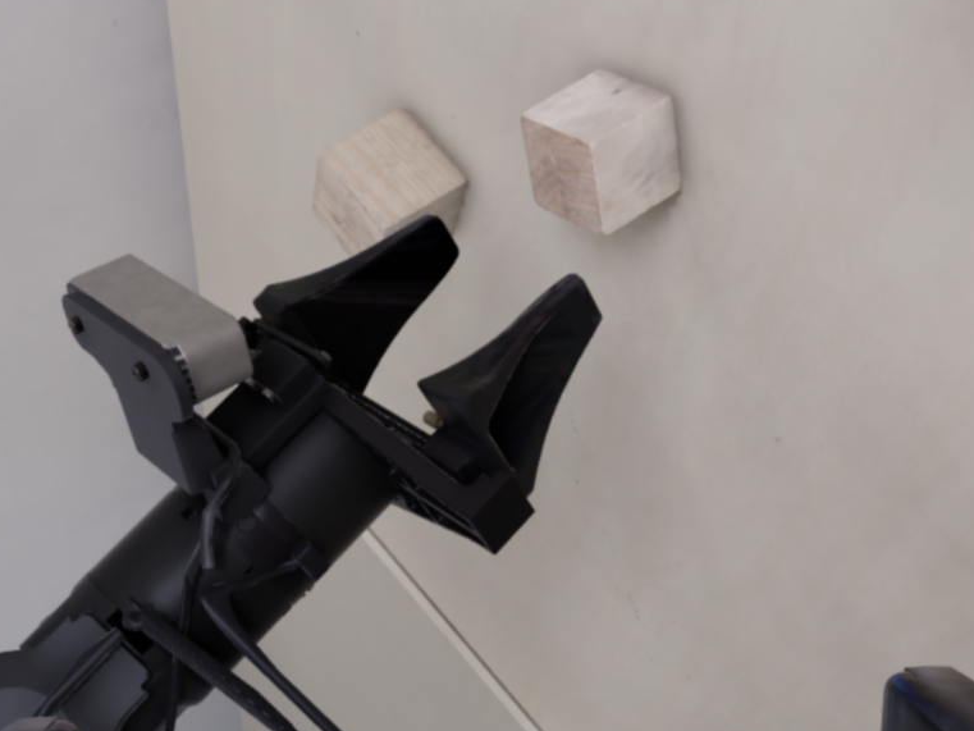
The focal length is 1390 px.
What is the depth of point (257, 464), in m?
0.446
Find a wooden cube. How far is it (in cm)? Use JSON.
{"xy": [585, 169], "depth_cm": 48.3}
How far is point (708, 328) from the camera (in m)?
0.550
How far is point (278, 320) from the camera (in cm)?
50.5
